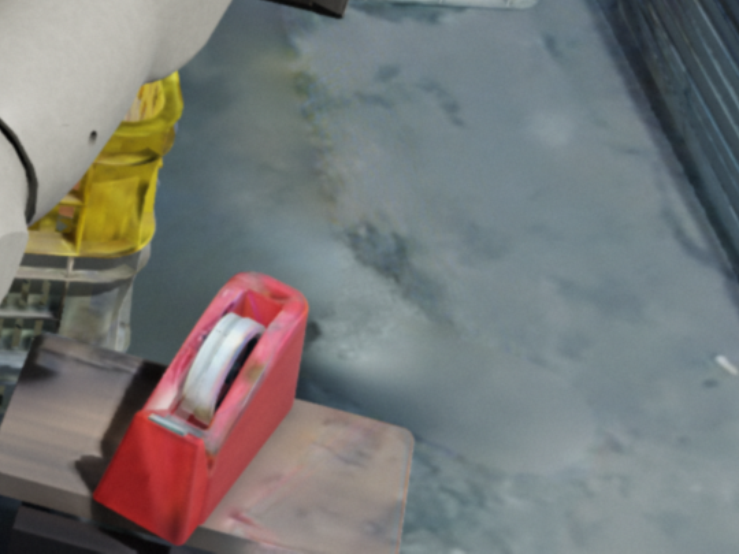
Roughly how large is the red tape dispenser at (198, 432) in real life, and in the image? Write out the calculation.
Physical size ≈ 22.2 cm
Edge pixels: (137, 523), (295, 289)
Apparent size = √((295 − 137)² + (523 − 289)²) = 282 px
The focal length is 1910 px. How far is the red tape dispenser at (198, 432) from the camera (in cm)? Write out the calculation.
Distance from the camera = focal length × physical size ÷ apparent size = 1910 × 22.2 ÷ 282 = 150.4 cm
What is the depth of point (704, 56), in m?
2.342
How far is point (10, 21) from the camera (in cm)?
97.2
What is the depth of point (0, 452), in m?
1.460
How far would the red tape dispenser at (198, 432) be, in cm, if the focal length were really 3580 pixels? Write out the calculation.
Distance from the camera = focal length × physical size ÷ apparent size = 3580 × 22.2 ÷ 282 = 281.8 cm
